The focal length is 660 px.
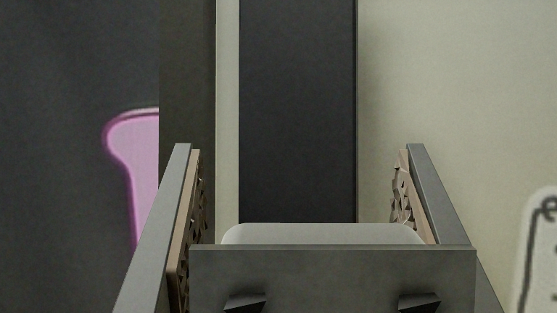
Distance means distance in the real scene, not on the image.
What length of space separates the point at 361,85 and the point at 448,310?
5.52 inches

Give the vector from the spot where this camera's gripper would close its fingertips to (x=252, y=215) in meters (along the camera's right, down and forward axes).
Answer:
(-0.012, 0.007, 0.003)

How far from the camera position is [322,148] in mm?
166

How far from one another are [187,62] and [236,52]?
0.052 ft

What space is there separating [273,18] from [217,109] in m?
0.05

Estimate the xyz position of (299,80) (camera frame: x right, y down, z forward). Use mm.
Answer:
(5, -19, 168)

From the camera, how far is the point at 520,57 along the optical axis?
185 millimetres

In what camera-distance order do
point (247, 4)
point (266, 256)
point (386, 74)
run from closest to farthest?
point (266, 256) → point (247, 4) → point (386, 74)

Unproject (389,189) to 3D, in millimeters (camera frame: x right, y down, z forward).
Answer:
(32, 10, 195)

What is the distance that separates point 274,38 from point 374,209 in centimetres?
6.0

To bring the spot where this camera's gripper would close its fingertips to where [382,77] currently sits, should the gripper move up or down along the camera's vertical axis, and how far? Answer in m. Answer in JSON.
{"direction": "up", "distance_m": 0.032}

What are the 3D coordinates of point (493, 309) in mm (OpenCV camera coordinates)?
(37, 26, 114)

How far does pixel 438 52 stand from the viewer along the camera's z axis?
0.19 meters

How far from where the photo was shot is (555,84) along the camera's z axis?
7.15 inches

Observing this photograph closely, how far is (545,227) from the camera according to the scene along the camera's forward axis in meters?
0.18

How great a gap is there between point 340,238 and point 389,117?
0.13m

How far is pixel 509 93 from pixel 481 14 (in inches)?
0.94

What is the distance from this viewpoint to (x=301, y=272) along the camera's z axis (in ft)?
0.20

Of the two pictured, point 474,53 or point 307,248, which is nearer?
point 307,248

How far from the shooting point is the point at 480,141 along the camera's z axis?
18.7 cm

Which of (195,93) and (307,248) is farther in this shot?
(195,93)

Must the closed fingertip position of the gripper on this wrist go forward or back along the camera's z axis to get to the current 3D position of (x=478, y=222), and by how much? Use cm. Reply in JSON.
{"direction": "forward", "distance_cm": 1.9}

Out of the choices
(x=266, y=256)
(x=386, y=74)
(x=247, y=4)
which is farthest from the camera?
(x=386, y=74)

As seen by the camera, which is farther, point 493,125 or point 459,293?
point 493,125

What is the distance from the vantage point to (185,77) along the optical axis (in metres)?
0.21

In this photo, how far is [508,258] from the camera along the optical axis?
184 mm

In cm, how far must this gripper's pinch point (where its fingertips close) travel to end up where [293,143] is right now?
1.2
